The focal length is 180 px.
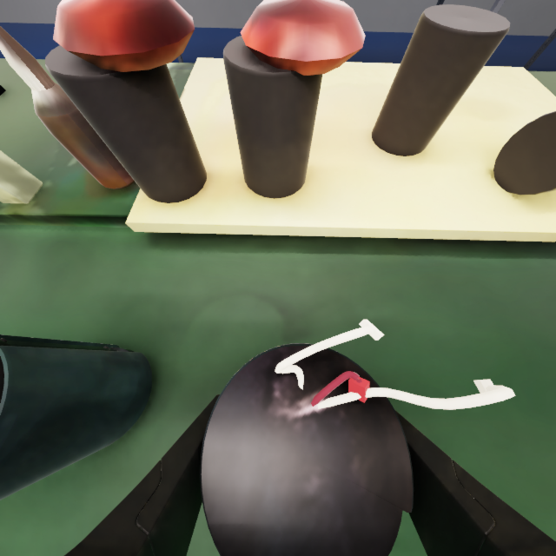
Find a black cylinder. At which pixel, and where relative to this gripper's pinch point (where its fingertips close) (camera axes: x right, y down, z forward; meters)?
[311,474], offset (0.004, 0.002, -0.035)

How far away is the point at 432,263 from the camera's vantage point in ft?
0.709

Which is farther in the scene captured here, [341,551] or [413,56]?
[413,56]

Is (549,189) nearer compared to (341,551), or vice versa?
(341,551)

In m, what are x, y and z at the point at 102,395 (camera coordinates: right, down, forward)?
(-0.108, 0.073, 0.114)

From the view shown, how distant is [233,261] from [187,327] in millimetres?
83

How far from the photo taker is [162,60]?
11.4 centimetres

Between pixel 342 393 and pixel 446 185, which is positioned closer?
pixel 342 393

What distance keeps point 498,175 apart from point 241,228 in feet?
1.006

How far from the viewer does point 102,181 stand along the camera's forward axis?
0.712 ft

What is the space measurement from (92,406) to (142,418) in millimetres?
62

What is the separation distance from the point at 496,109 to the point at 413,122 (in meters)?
0.224

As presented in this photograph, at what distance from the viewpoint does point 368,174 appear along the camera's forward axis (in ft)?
0.737

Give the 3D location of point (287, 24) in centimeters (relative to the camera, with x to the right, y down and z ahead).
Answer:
(0.5, -14.2, 10.4)

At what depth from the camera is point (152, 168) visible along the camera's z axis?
0.165 metres

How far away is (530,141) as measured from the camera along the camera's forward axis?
189 millimetres

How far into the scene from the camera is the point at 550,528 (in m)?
0.130

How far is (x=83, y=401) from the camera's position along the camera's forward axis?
10.3 centimetres
